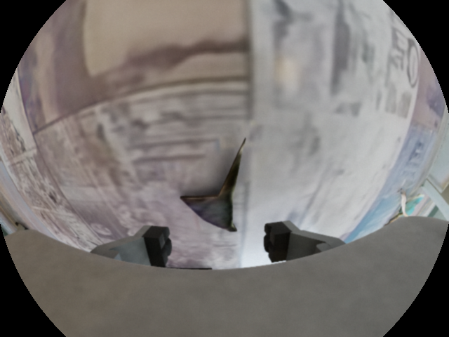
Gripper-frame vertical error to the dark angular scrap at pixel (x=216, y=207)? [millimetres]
The up/down offset of the dark angular scrap at pixel (x=216, y=207) from the tool axis, in the end effector's frame, is 13 millimetres up.
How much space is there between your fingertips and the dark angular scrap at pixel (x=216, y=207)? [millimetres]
Around 21 millimetres to the dark angular scrap at pixel (x=216, y=207).
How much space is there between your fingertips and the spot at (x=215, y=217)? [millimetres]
Around 24 millimetres to the spot at (x=215, y=217).
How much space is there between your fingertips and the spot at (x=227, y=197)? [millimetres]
Around 25 millimetres to the spot at (x=227, y=197).
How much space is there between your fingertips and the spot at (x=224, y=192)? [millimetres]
Around 27 millimetres to the spot at (x=224, y=192).
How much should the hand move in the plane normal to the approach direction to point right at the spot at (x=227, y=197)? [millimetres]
To center the spot at (x=227, y=197) on the tool axis, the gripper moves 7 millimetres right and 21 millimetres up.
